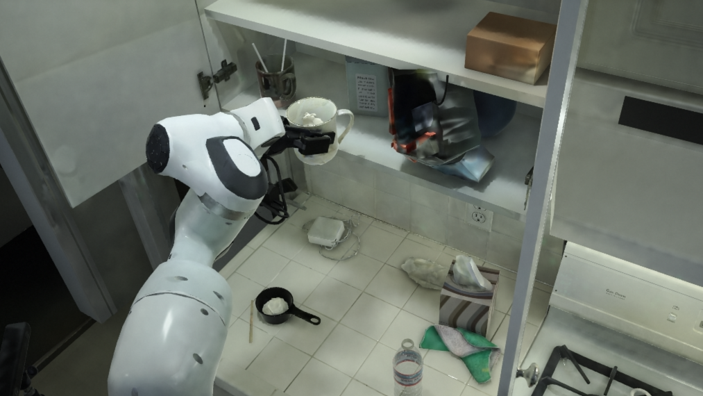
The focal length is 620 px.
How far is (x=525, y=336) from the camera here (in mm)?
1431

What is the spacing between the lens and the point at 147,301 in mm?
651

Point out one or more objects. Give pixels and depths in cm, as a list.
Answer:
- green cloth (436, 339): 142.7 cm
- grate (542, 387): 133.6 cm
- brown mug (277, 87): 131.2 cm
- white power adapter (329, 236): 167.1 cm
- bag (420, 127): 105.7 cm
- cabinet door (549, 133): 51.1 cm

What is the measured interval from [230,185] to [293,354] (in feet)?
2.313

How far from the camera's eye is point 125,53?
3.695ft

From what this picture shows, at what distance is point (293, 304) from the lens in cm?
148.5

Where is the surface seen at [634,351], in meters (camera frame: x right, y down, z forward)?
(0.630, 0.342, 1.378)

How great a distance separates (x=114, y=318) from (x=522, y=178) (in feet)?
7.110

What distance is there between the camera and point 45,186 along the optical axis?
2.240m

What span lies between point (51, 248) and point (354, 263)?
4.795 feet

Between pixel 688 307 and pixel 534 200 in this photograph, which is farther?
pixel 688 307

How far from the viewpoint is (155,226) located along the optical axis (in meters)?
2.633

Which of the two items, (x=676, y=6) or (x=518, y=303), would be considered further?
(x=676, y=6)

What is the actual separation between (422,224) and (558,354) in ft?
1.565

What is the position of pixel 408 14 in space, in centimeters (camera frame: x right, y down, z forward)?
(10.6, -33.9, 114.9)

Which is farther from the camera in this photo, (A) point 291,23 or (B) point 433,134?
(A) point 291,23

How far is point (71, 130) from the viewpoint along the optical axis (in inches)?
43.12

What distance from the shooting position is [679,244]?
0.744 meters
